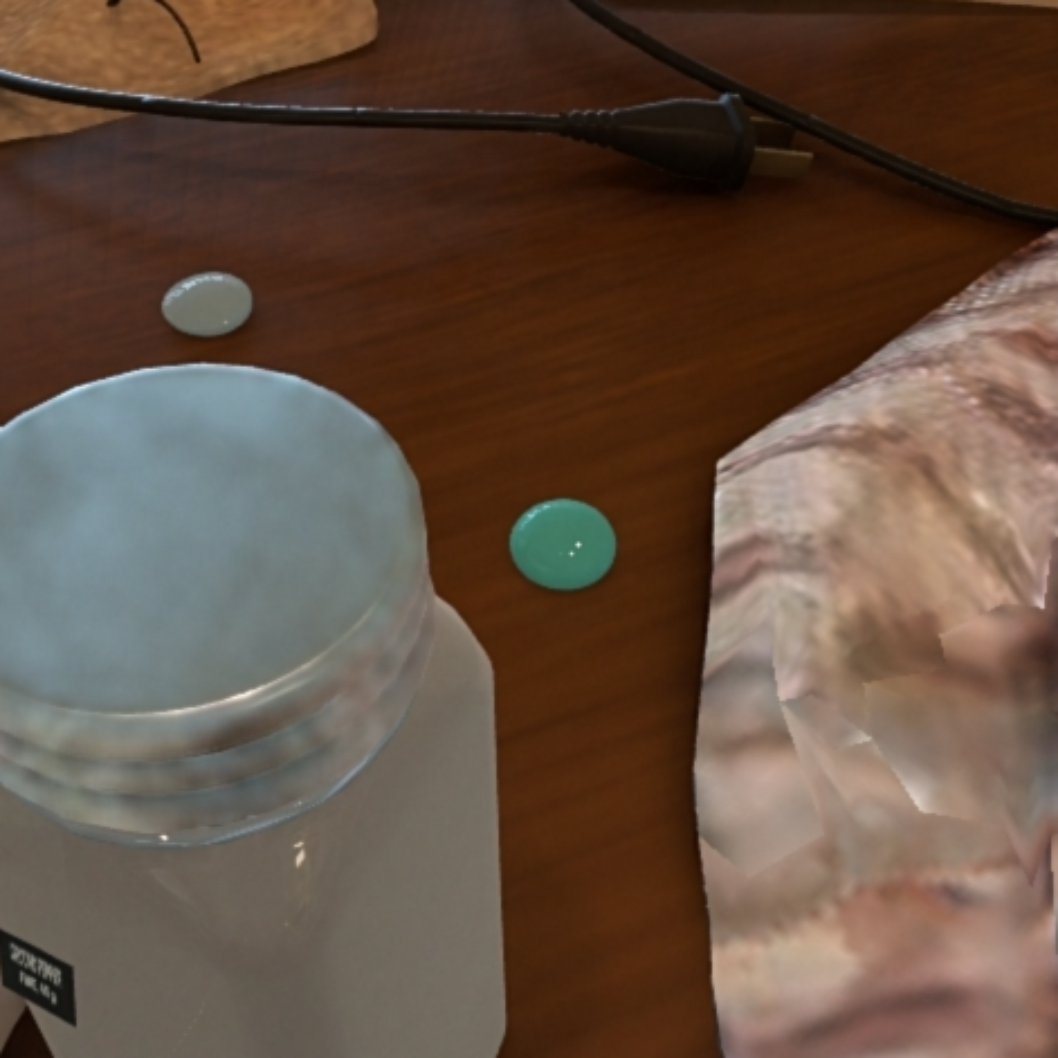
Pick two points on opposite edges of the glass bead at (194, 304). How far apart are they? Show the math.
Real size: about 1.9 cm
Endpoints: (162, 304), (251, 304)
Size in the image = 251 - 162 = 89 px
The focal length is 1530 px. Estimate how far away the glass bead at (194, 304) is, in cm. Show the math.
Depth = focal length * real size / size in the image = 1530 * 1.9 / 89 = 32.7 cm
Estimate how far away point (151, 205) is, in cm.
35.4
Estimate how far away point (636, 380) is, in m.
0.308
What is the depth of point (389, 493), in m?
0.132
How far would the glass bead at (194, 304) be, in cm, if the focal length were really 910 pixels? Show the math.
Depth = focal length * real size / size in the image = 910 * 1.9 / 89 = 19.4 cm
